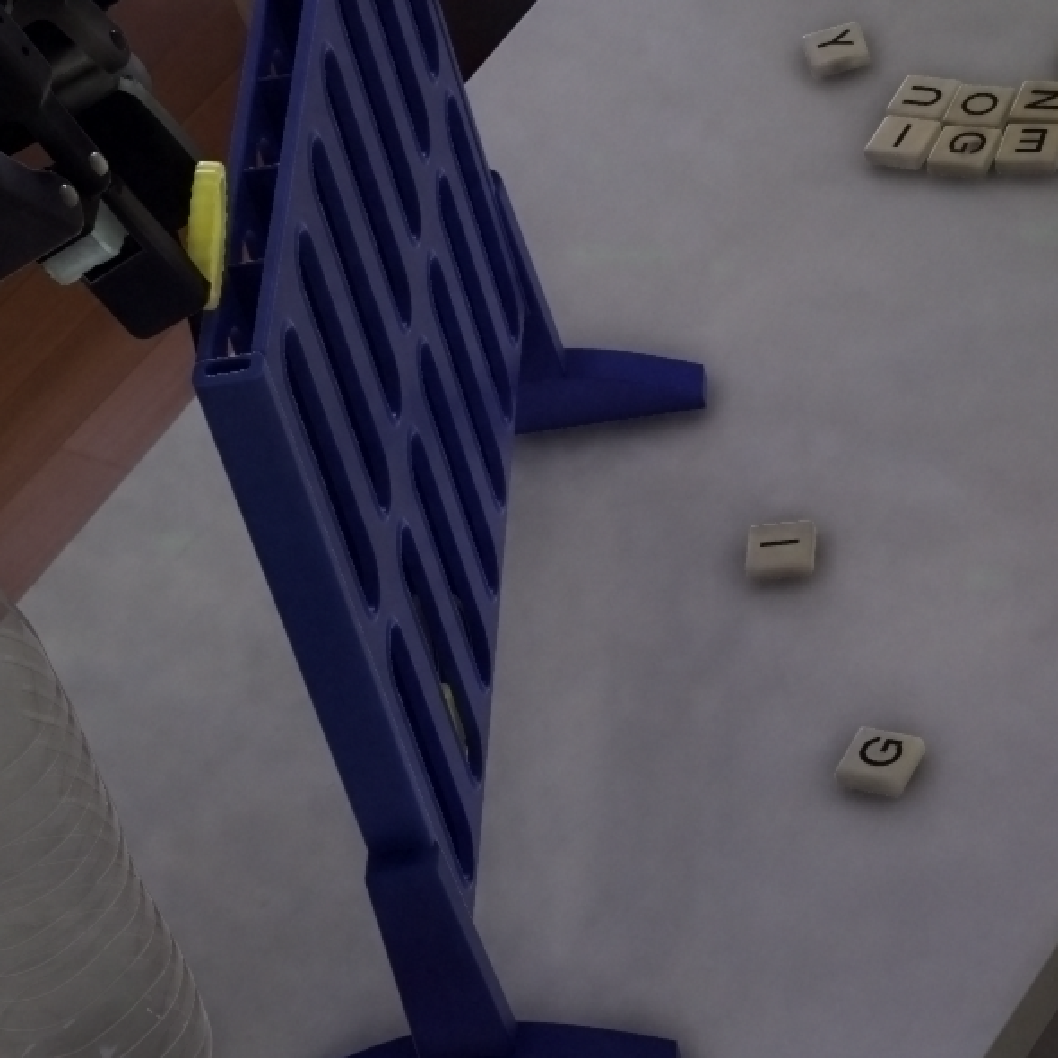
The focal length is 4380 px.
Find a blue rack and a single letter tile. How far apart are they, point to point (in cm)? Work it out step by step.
Blue rack: pixel (381, 391), depth ≈ 107.4 cm
Single letter tile: pixel (764, 549), depth ≈ 123.6 cm
Difference in the image plane ≈ 11.7 cm
Depth difference = 123.6 - 107.4 = 16.2 cm
Distance = √(difference in the image plane² + depth difference²) = √(11.7² + 16.2²) = 20.0 cm
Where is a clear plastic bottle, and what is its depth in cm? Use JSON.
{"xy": [69, 1046], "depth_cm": 110.8}
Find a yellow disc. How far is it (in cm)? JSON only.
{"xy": [208, 259], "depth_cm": 96.0}
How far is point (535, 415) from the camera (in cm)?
130.0
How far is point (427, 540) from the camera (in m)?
1.106
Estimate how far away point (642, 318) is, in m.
1.331
